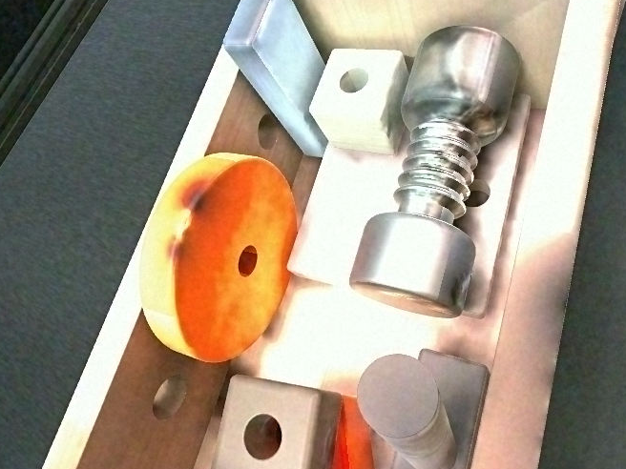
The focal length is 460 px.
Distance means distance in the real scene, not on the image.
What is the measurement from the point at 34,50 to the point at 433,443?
35.6 cm

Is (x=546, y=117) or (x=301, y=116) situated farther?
(x=301, y=116)

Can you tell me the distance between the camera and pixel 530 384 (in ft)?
0.313

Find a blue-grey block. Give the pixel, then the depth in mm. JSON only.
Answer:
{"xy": [260, 52], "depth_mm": 148}

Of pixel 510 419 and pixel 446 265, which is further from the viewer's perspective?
pixel 446 265

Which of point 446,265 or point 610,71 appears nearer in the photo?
point 446,265

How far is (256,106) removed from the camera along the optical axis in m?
0.174

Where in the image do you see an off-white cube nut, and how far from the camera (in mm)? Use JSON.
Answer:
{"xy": [368, 121], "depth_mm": 162}

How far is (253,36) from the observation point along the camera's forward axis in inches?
5.70

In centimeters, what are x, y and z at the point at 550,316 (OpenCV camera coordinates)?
(5.2, 1.8, 9.9)

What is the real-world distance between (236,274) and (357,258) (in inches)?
1.67

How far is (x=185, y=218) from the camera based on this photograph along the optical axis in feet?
0.427

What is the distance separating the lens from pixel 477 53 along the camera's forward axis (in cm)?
14.4

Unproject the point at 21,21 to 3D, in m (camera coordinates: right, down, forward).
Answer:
(-0.204, -0.149, 0.329)

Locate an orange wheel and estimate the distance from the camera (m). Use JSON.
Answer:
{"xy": [246, 205], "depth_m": 0.153}

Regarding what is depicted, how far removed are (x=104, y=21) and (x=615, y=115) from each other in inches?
12.97

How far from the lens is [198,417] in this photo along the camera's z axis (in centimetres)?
17.6

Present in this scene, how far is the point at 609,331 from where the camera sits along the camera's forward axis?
0.509ft

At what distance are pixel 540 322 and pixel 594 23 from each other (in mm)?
81

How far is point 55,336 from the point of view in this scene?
0.248 metres
